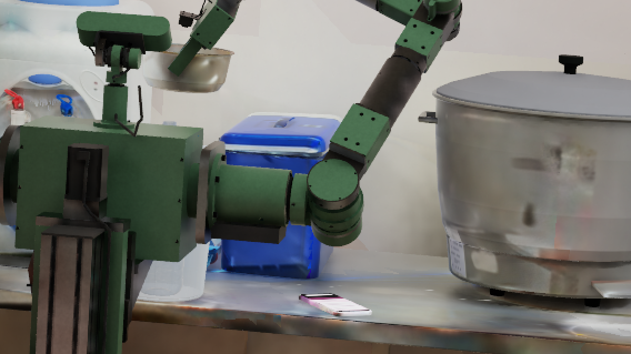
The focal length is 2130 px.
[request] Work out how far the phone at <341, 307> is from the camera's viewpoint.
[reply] 3.89 m
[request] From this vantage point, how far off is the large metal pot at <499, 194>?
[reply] 3.99 m
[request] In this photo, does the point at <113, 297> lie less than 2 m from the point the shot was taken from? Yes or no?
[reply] No
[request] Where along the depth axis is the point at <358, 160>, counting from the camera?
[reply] 3.40 m
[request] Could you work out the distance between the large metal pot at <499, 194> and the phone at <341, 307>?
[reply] 0.38 m
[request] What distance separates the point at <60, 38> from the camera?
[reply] 4.16 m
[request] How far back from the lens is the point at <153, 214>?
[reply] 3.40 m
